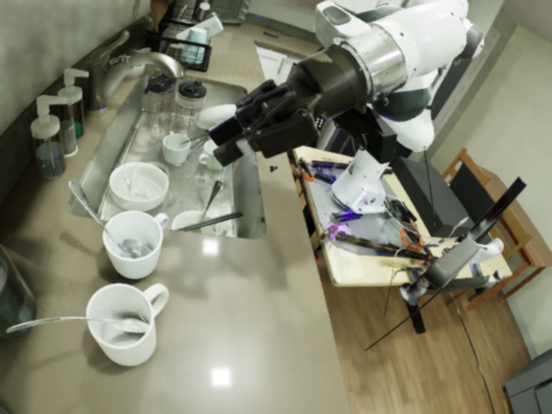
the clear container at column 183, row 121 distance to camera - 901 mm.
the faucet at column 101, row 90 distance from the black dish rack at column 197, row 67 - 497 mm.
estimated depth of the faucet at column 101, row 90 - 578 mm.
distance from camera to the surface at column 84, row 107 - 630 mm.
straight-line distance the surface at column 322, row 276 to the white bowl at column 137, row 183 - 1297 mm.
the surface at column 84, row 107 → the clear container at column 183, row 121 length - 346 mm.
